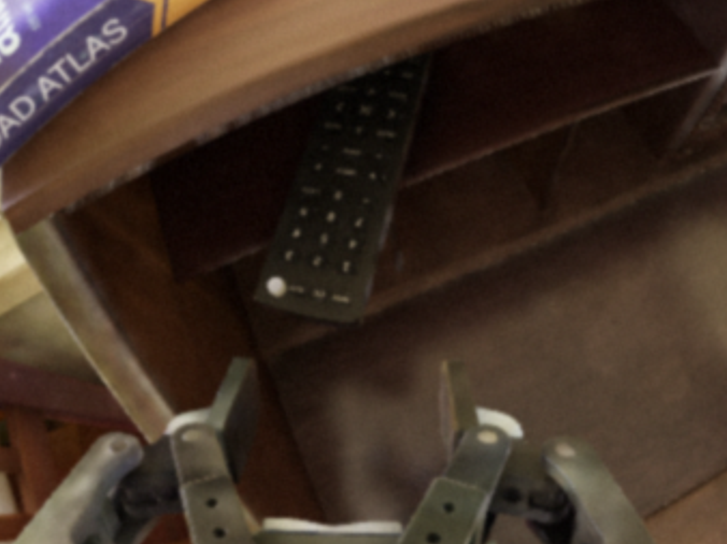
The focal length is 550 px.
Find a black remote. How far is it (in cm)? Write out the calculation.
Location: (332, 183)
Edge pixels: (299, 166), (397, 193)
Size in pixels = √((397 − 299)² + (193 − 166)²) = 102 px
Actual size ≈ 4.9 cm
Distance = focal length × actual size / size in pixels = 550 × 4.9 / 102 = 26.4 cm
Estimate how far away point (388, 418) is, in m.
0.379
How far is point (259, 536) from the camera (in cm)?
10.4
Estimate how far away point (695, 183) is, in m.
0.405
